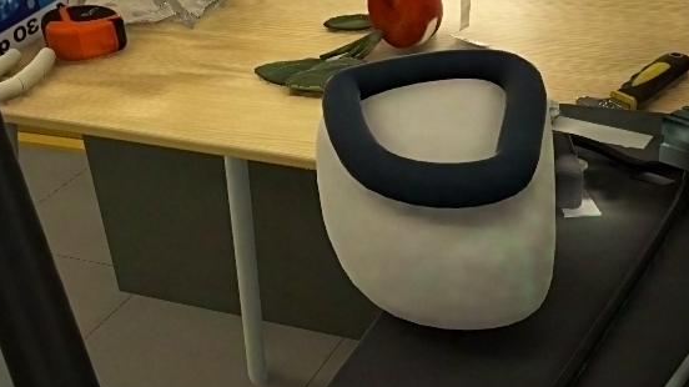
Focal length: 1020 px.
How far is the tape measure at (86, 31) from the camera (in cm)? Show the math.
Physical span ≈ 8.7 cm
Edges: (43, 38), (124, 25)
Apparent span = √((124 - 43)² + (38 - 25)²) = 82 px
Distance from the camera = focal length × physical span / apparent span = 1020 × 8.7 / 82 = 108.2 cm
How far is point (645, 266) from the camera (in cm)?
47.5
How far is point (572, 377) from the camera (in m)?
0.413
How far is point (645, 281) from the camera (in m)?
0.474
